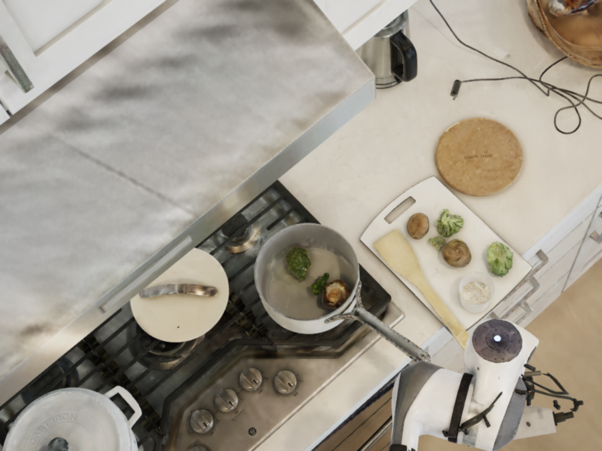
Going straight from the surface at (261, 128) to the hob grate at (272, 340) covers 0.81 metres.
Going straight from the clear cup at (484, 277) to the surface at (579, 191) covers 0.30 metres.
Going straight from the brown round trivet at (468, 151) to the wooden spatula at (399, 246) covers 0.27 metres.
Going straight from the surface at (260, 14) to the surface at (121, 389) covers 0.87 metres.
